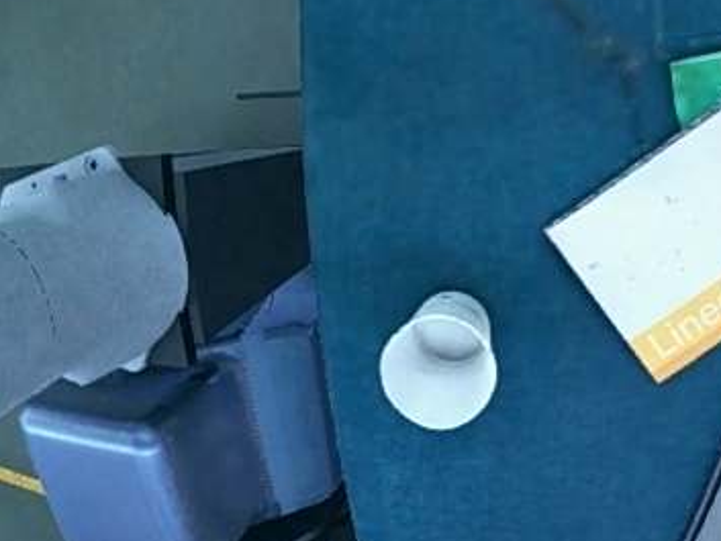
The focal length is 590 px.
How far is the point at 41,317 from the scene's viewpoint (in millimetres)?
321

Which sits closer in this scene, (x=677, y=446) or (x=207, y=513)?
(x=677, y=446)

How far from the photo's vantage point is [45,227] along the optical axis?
0.356 metres

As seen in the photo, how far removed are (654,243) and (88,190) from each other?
400 mm

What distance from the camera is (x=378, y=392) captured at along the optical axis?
45.1cm

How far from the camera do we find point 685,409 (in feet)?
1.279

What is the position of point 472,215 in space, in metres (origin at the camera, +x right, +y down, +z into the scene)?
(0.077, -0.038, 0.395)

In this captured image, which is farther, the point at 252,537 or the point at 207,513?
the point at 252,537

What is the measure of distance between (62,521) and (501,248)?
22.10 inches

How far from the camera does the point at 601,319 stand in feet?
1.278

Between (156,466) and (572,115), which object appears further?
(156,466)

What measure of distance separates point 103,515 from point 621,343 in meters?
0.527

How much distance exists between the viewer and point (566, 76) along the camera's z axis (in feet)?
1.160

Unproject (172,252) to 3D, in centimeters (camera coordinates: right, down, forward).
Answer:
(-14.6, -1.2, 44.2)

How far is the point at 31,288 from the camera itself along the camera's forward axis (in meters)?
0.317

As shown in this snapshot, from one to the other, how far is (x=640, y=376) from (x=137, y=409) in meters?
0.445

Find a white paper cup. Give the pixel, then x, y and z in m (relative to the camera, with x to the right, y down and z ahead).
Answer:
(440, 392), at (0.051, 0.082, 0.385)

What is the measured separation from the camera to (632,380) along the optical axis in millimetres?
395
